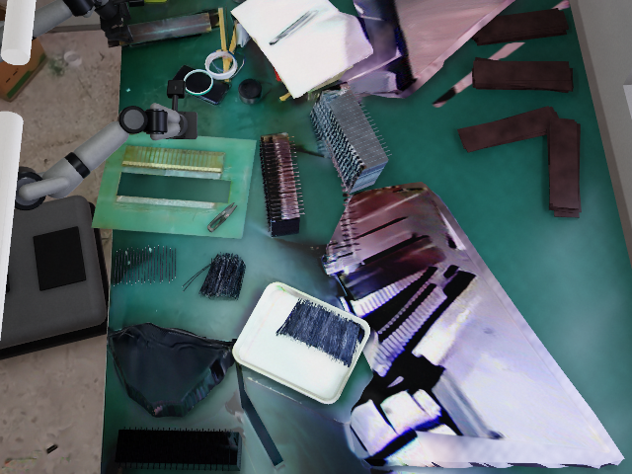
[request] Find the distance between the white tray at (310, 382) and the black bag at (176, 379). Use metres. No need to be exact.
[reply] Estimated: 0.3 meters.
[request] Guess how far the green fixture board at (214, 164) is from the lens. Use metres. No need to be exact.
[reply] Around 2.3 meters.
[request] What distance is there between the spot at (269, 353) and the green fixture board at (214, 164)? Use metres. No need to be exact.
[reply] Just about 0.5 meters.
